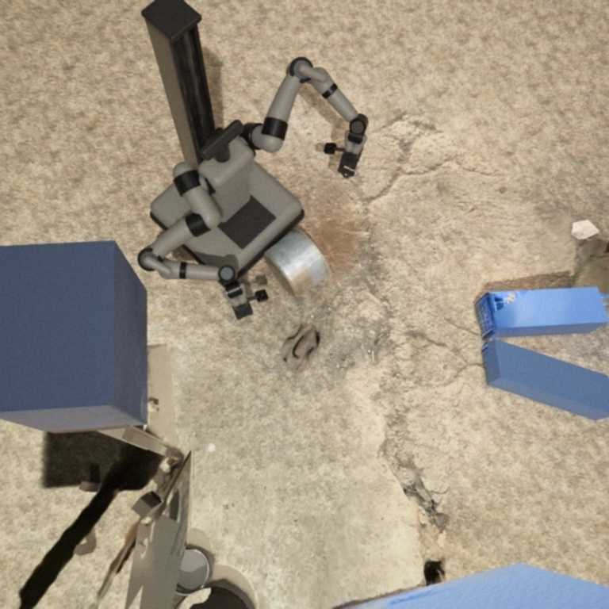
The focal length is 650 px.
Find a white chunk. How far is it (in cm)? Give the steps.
Position in the image: (584, 227)
Edge pixels: (571, 232), (595, 226)
Apparent size = √((595 - 571)² + (232 - 226)²) = 25 px
Physical size ≈ 11.1 cm
Distance from the camera = focal length · physical size / apparent size = 650 · 11.1 / 25 = 288.6 cm
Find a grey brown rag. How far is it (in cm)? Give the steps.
Position in the image: (296, 353)
Edge pixels: (287, 364), (315, 326)
Apparent size = √((315 - 287)² + (364 - 326)²) = 47 px
Physical size ≈ 20.2 cm
Distance from the camera = focal length · physical size / apparent size = 650 · 20.2 / 47 = 279.4 cm
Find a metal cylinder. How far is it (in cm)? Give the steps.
Position in the image: (297, 275)
Edge pixels: (279, 240), (314, 286)
Apparent size = √((314 - 279)² + (286 - 240)²) = 58 px
Physical size ≈ 23.6 cm
Distance from the camera = focal length · physical size / apparent size = 650 · 23.6 / 58 = 264.5 cm
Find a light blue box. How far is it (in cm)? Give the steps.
Position in the image: (492, 314)
Edge pixels: (476, 316), (604, 309)
Apparent size = √((604 - 476)² + (316 - 309)²) = 128 px
Physical size ≈ 50.9 cm
Distance from the camera = focal length · physical size / apparent size = 650 · 50.9 / 128 = 258.5 cm
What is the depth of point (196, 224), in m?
2.275
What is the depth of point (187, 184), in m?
2.261
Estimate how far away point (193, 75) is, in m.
1.931
